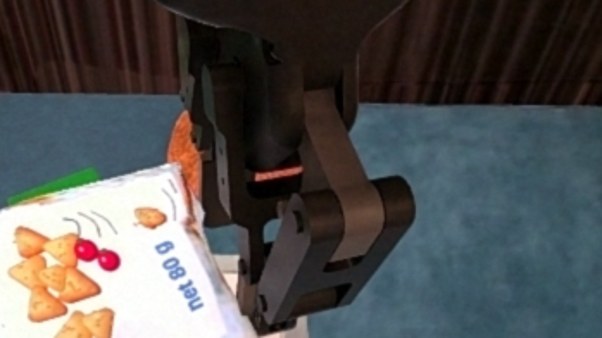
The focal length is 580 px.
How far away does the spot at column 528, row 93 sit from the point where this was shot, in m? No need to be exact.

I'd estimate 0.86m.

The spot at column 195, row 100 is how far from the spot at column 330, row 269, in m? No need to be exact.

Looks like 0.08m.

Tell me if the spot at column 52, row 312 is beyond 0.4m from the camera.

No.

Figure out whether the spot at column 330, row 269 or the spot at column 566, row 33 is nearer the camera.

Looks like the spot at column 330, row 269.

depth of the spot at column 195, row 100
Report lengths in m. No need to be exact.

Around 0.19m.

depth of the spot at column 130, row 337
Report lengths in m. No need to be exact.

0.18m, roughly.

